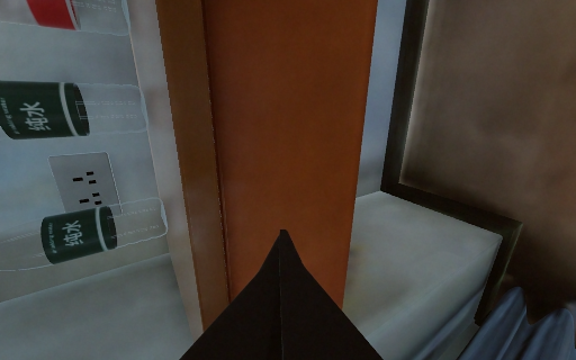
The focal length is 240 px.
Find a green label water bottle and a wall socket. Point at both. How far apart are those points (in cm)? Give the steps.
Green label water bottle: at (62, 109), depth ≈ 25.9 cm
Wall socket: at (61, 163), depth ≈ 36.5 cm
Difference in the image plane ≈ 11.6 cm
Depth difference = 36.5 - 25.9 = 10.6 cm
Straight-line distance = √(difference in the image plane² + depth difference²) = √(11.6² + 10.6²) = 15.7 cm
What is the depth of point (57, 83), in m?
0.27
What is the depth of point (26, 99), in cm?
24.4
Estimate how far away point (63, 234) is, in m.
0.29
